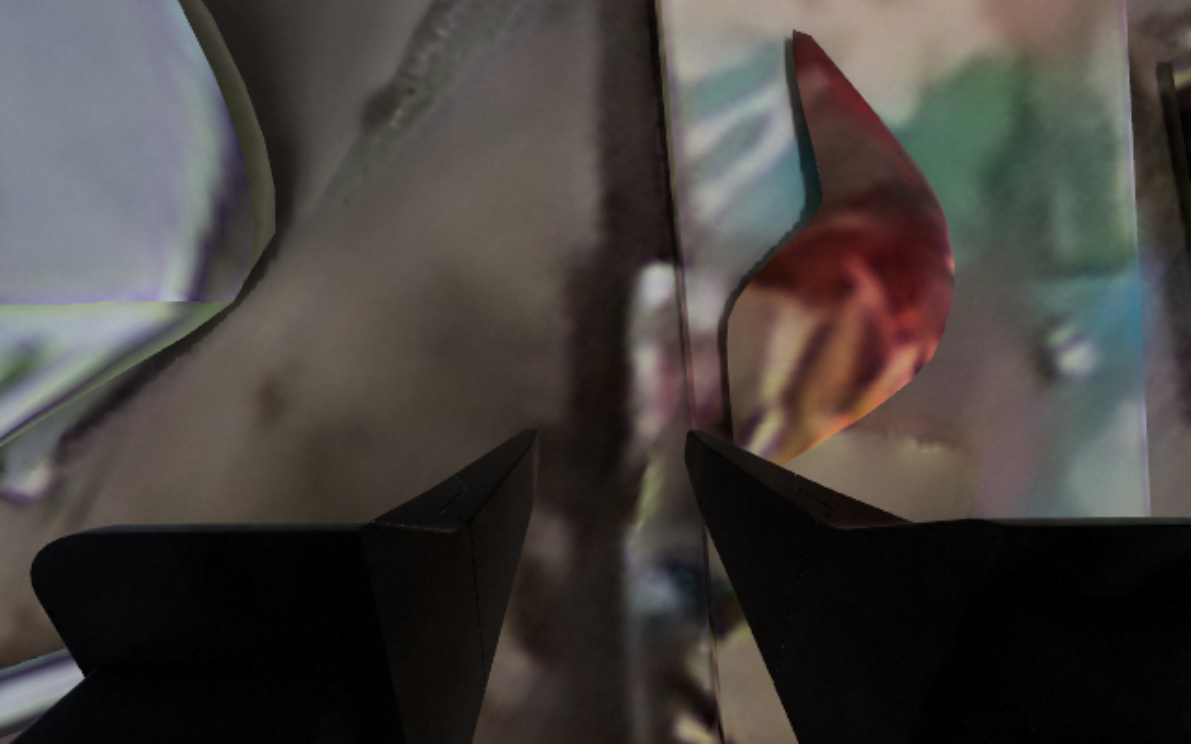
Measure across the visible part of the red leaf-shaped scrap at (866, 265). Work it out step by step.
Physical size ~ 6.9 cm
Opposite edges: (784, 247), (954, 285)
Size in the image = sqrt((954 - 784)**2 + (285 - 247)**2) = 174 px
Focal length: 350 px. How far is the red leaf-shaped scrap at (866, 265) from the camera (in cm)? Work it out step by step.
Distance from the camera = focal length * physical size / size in the image = 350 * 6.9 / 174 = 13.9 cm
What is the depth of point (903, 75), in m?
0.174
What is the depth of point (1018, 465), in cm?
17.6
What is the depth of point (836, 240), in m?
0.145
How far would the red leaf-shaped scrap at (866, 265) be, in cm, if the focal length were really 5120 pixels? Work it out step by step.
Distance from the camera = focal length * physical size / size in the image = 5120 * 6.9 / 174 = 203.0 cm
